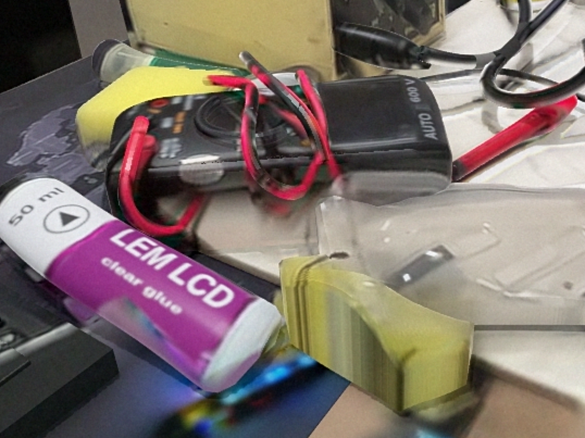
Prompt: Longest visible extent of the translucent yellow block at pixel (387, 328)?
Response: About 5.6cm, I think.

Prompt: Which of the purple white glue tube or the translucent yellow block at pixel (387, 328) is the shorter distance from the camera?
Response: That's the translucent yellow block.

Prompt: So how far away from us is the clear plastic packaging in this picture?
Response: 22.8cm, roughly.

